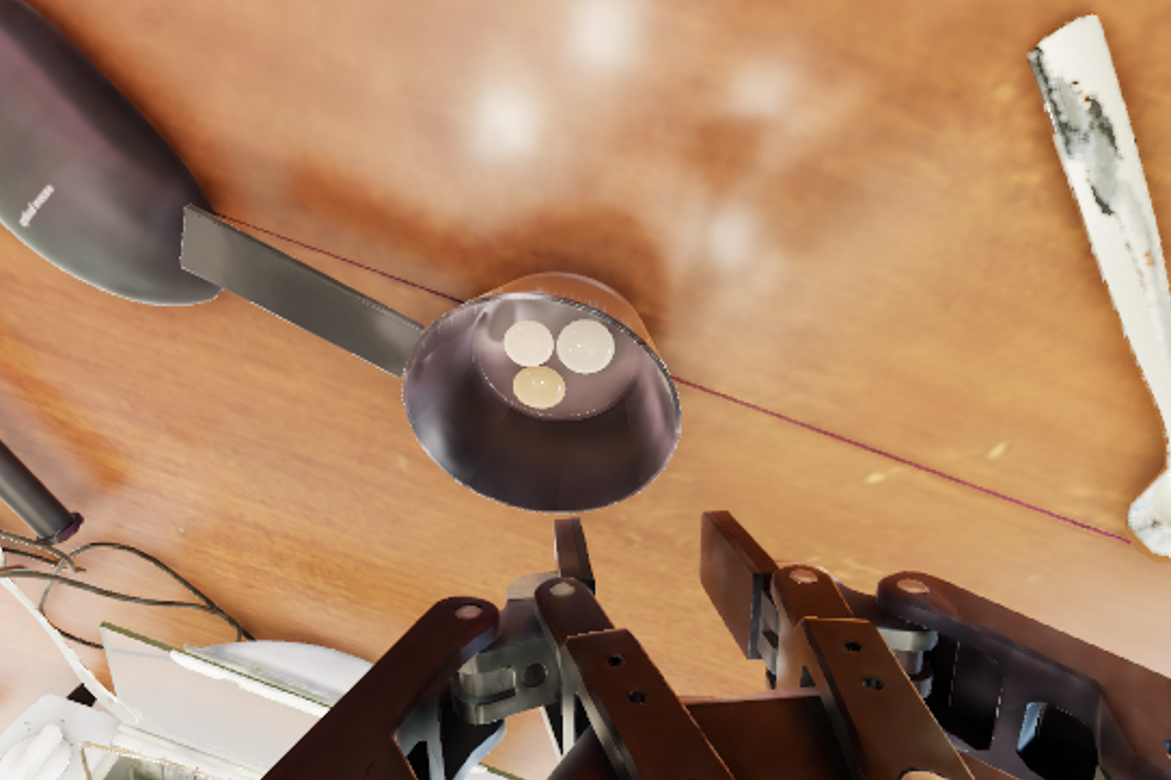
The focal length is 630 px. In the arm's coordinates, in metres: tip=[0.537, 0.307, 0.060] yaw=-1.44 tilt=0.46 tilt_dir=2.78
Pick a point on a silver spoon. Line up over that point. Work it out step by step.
Silver spoon: at (1135, 257)
Going straight down, the gripper lands at: (646, 422)
Error right in the picture ≈ 0.127 m
Error up in the picture ≈ 0.059 m
Picture right, in the arm's axes = (cos(yaw), sin(yaw)) = (cos(-1.44), sin(-1.44)) = (0.130, -0.991)
Picture up, in the arm's axes = (-sin(yaw), cos(yaw)) = (0.991, 0.130)
Move = error right × picture right + error up × picture up = 0.127 × (0.130, -0.991) + 0.059 × (0.991, 0.130) = (0.075, -0.118) m
Target = tip + move = (0.537, 0.307) + (0.075, -0.118) = (0.612, 0.189) m
Distance to move = √(0.075² + (-0.118)²) = 0.140 m
Lined up before the move (within 0.02 m)? 0.140 ≥ 0.02, so no
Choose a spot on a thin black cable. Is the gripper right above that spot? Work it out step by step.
Thin black cable: at (214, 610)
Going straight down, the gripper lands at: (646, 422)
Error right in the picture ≈ -0.235 m
Error up in the picture ≈ -0.175 m
Picture right, in the arm's axes = (cos(yaw), sin(yaw)) = (cos(-1.44), sin(-1.44)) = (0.130, -0.991)
Picture up, in the arm's axes = (-sin(yaw), cos(yaw)) = (0.991, 0.130)
Move = error right × picture right + error up × picture up = -0.235 × (0.130, -0.991) + (-0.175) × (0.991, 0.130) = (-0.204, 0.210) m
Target = tip + move = (0.537, 0.307) + (-0.204, 0.210) = (0.333, 0.517) m
Distance to move = √((-0.204)² + 0.210²) = 0.293 m
Lined up (within 0.02 m)? 0.293 ≥ 0.02, so no
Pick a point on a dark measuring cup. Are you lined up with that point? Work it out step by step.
Dark measuring cup: at (576, 440)
Going straight down, the gripper lands at: (646, 422)
Error right in the picture ≈ -0.025 m
Error up in the picture ≈ -0.021 m
Picture right, in the arm's axes = (cos(yaw), sin(yaw)) = (cos(-1.44), sin(-1.44)) = (0.130, -0.991)
Picture up, in the arm's axes = (-sin(yaw), cos(yaw)) = (0.991, 0.130)
Move = error right × picture right + error up × picture up = -0.025 × (0.130, -0.991) + (-0.021) × (0.991, 0.130) = (-0.024, 0.022) m
Target = tip + move = (0.537, 0.307) + (-0.024, 0.022) = (0.513, 0.329) m
Distance to move = √((-0.024)² + 0.022²) = 0.033 m
Lined up (within 0.02 m)? 0.033 ≥ 0.02, so no
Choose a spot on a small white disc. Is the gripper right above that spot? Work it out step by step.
Small white disc: at (529, 339)
Going straight down, the gripper lands at: (646, 422)
Error right in the picture ≈ -0.043 m
Error up in the picture ≈ 0.020 m
Picture right, in the arm's axes = (cos(yaw), sin(yaw)) = (cos(-1.44), sin(-1.44)) = (0.130, -0.991)
Picture up, in the arm's axes = (-sin(yaw), cos(yaw)) = (0.991, 0.130)
Move = error right × picture right + error up × picture up = -0.043 × (0.130, -0.991) + 0.020 × (0.991, 0.130) = (0.014, 0.045) m
Target = tip + move = (0.537, 0.307) + (0.014, 0.045) = (0.551, 0.352) m
Distance to move = √(0.014² + 0.045²) = 0.047 m
Lined up (within 0.02 m)? 0.047 ≥ 0.02, so no
